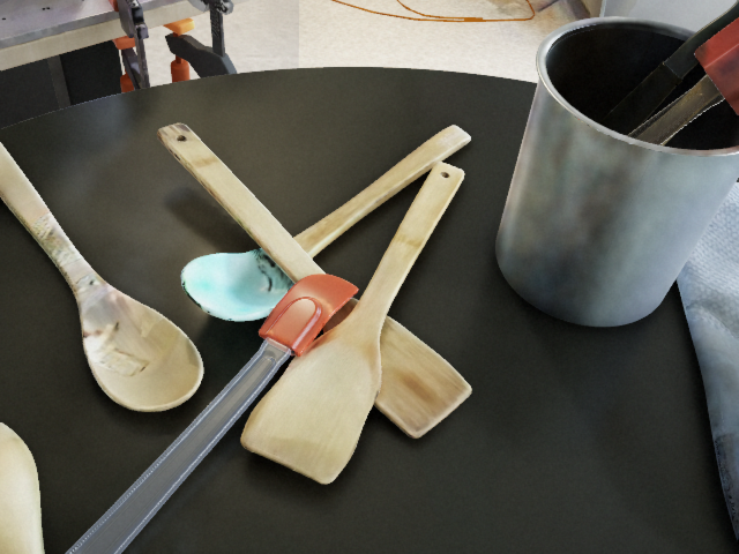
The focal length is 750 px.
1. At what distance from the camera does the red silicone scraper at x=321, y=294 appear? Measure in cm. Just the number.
47.9
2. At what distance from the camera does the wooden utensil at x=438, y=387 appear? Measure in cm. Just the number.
46.1
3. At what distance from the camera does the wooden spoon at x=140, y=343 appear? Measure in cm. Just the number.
46.2
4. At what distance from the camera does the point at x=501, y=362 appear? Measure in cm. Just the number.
48.4
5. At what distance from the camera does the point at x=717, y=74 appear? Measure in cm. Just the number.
45.0
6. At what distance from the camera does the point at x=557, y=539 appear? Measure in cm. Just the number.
40.5
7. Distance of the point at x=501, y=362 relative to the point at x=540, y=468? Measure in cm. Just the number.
7.6
